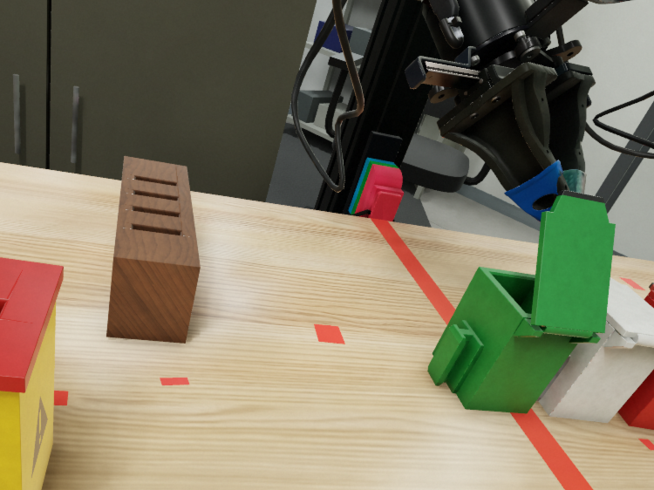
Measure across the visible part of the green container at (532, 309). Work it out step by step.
Real size ≈ 12.9 cm
Edge pixels: (451, 391), (615, 227)
Apparent size = √((615 − 451)² + (391 − 227)²) = 232 px
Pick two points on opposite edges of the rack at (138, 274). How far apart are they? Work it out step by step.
Real size ≈ 4.6 cm
Edge pixels: (114, 246), (198, 254)
Apparent size = √((198 − 114)² + (254 − 246)²) = 84 px
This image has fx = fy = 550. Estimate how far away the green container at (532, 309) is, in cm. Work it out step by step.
Depth = focal length × real size ÷ apparent size = 550 × 12.9 ÷ 232 = 30.6 cm
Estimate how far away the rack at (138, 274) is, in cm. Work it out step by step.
Depth = focal length × real size ÷ apparent size = 550 × 4.6 ÷ 84 = 30.1 cm
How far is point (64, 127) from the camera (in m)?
1.03
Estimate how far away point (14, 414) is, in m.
0.16
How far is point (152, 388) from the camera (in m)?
0.29
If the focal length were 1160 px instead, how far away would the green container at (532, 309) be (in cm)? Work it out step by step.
Depth = focal length × real size ÷ apparent size = 1160 × 12.9 ÷ 232 = 64.5 cm
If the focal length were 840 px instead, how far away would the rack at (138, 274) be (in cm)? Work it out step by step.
Depth = focal length × real size ÷ apparent size = 840 × 4.6 ÷ 84 = 46.0 cm
